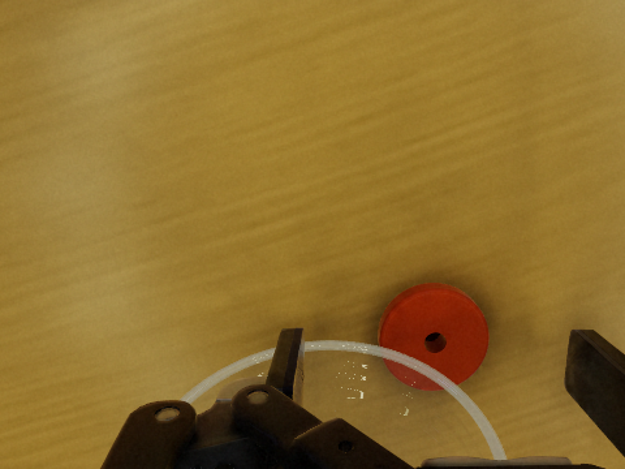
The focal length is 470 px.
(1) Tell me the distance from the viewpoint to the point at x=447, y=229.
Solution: 15.8cm.
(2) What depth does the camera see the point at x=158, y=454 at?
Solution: 9.0cm.
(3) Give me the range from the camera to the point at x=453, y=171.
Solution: 15.4cm.
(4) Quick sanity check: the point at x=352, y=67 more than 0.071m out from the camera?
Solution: Yes.
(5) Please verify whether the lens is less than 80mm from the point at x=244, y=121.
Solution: No.
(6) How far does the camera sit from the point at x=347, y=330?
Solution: 16.8cm.
